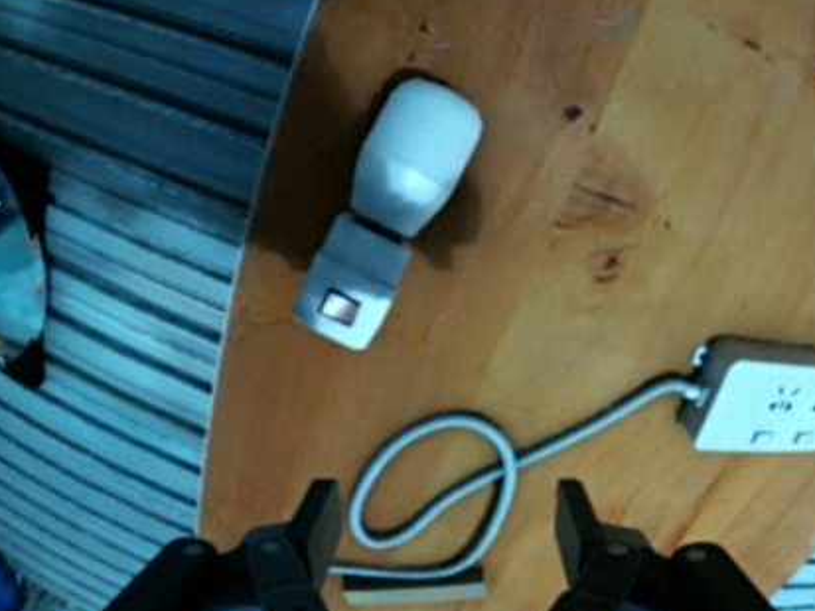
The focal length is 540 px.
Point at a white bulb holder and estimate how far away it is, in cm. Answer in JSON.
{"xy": [356, 310], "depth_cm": 23.7}
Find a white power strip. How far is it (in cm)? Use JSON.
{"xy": [752, 410], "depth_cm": 31.2}
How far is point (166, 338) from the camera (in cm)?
32.3
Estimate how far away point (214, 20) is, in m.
0.262
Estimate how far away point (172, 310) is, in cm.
31.6
